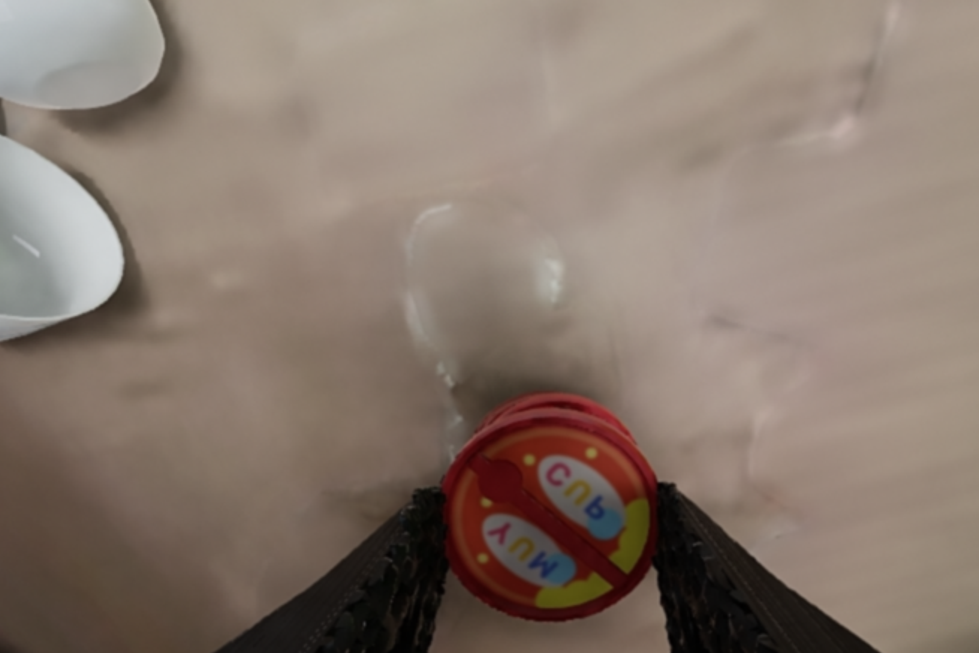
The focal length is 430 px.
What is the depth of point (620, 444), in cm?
9.1
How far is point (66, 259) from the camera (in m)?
0.124
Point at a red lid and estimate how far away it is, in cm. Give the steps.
Location: (544, 506)
Endpoints: (443, 520), (655, 509)
Span in the image = sqrt((655 - 443)**2 + (520 - 509)**2) = 212 px
Real span ~ 4.7 cm
Depth = focal length * real span / span in the image = 430 * 4.7 / 212 = 9.5 cm
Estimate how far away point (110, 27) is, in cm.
9.5
